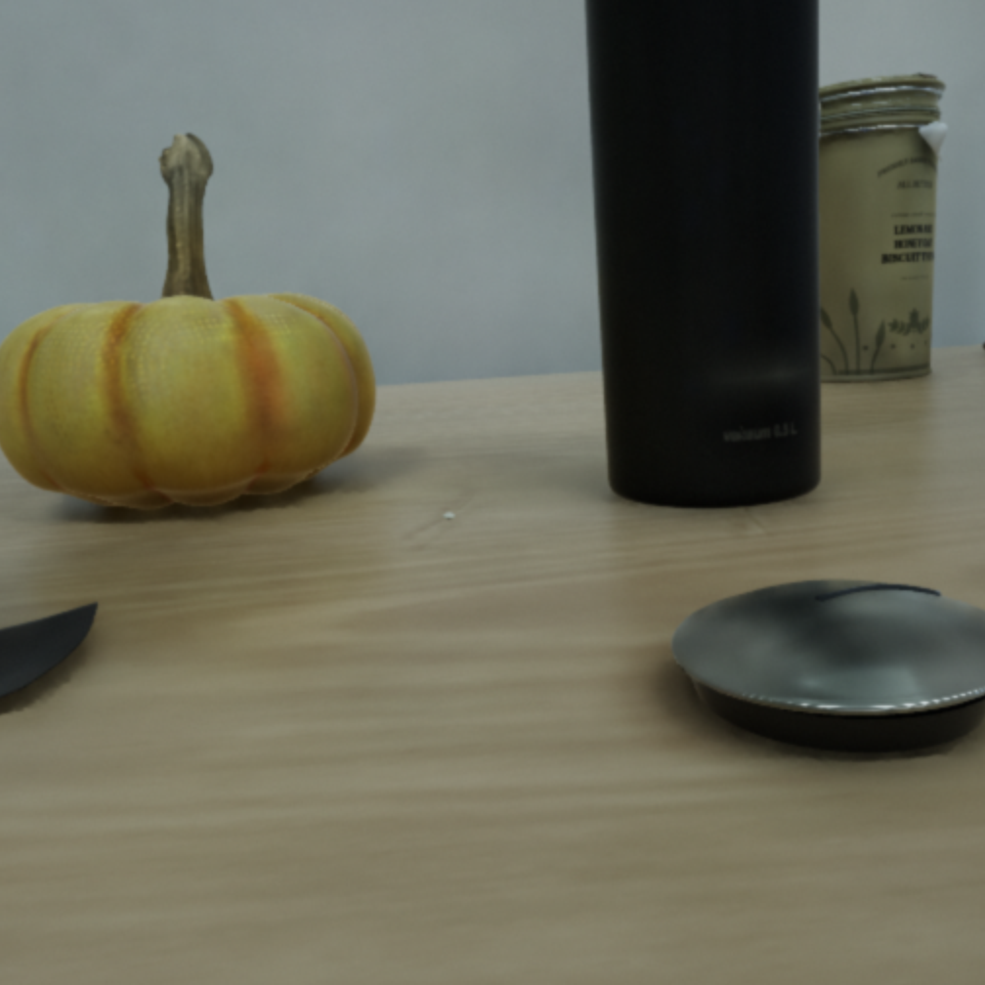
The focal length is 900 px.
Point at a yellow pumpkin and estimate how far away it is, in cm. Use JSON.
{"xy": [172, 397], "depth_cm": 26.4}
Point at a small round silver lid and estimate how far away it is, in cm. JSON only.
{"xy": [817, 675], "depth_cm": 11.7}
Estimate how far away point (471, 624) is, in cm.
17.5
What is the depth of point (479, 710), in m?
0.138
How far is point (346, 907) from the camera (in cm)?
9.4
